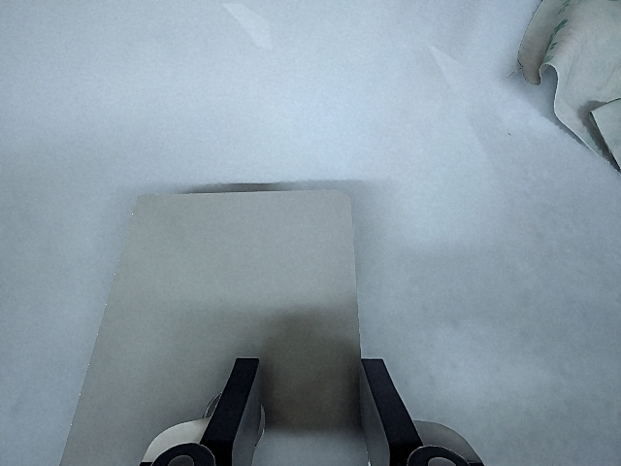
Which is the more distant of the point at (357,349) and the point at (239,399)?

Of the point at (357,349) and the point at (239,399), the camera is farther from the point at (357,349).

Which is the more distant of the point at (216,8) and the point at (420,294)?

Of the point at (216,8) and the point at (420,294), the camera is farther from the point at (216,8).

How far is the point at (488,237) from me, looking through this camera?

The photo places the point at (488,237) at a depth of 0.194 m.

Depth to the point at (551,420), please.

The point at (551,420) appears at a camera distance of 0.165 m.

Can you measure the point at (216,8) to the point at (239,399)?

The Euclidean distance from the point at (216,8) to the point at (239,399) measures 0.247 m.

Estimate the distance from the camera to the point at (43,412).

The point at (43,412) sits 0.149 m from the camera.

